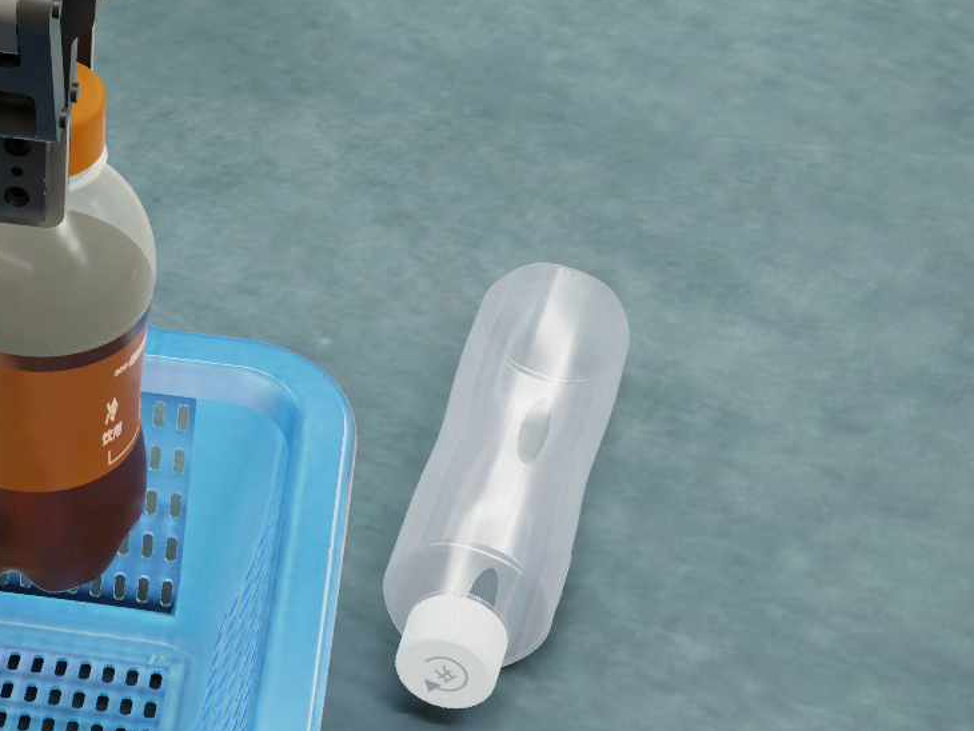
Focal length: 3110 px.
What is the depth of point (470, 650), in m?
0.939
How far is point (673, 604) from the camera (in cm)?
101.4
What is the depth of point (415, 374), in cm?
108.9
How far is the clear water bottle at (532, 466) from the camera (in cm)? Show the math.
Real size ≈ 5.0 cm
Endpoints: (437, 436), (585, 483)
Apparent size = √((585 − 437)² + (483 − 436)²) = 155 px
Depth = focal length × real size ÷ apparent size = 3110 × 5.0 ÷ 155 = 100.3 cm
